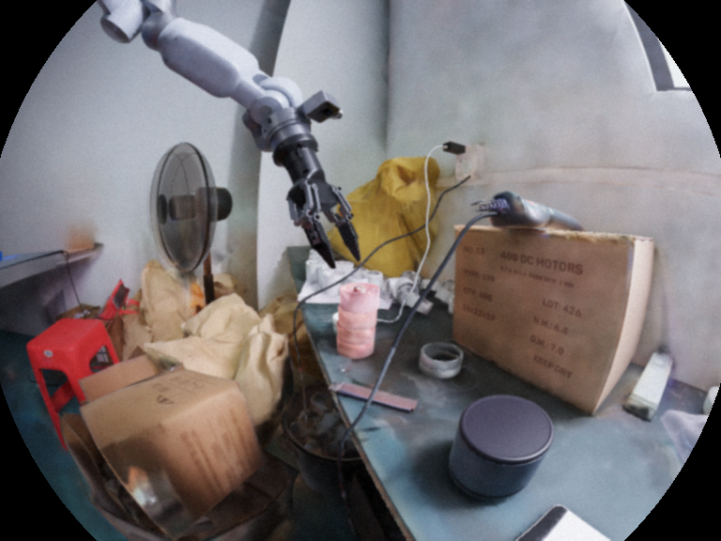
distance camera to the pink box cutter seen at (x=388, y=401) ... 250mm
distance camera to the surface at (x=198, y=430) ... 316mm
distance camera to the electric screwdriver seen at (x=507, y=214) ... 226mm
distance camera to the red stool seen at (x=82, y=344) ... 480mm
